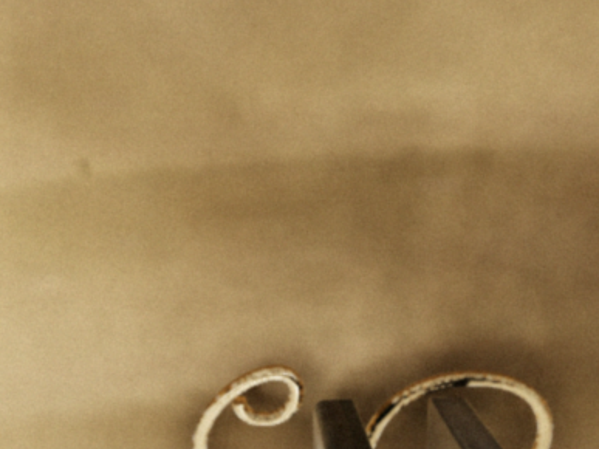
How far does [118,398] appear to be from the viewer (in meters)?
0.164

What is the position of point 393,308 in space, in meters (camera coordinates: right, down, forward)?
(0.017, 0.016, 0.160)

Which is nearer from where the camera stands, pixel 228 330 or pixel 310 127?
pixel 310 127

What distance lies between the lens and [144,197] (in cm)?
14.3

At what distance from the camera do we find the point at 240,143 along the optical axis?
0.140 m

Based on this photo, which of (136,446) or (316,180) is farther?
(136,446)

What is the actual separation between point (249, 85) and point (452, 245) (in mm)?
46

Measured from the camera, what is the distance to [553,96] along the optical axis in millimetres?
138

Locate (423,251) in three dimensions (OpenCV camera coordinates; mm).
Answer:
(22, 5, 153)

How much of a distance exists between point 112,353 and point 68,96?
51mm

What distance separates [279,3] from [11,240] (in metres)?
0.059

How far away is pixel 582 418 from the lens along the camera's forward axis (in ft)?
0.565

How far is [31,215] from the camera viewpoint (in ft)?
0.463

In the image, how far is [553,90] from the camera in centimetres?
13.7

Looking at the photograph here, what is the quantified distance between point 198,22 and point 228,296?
2.00 inches

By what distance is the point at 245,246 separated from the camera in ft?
0.494
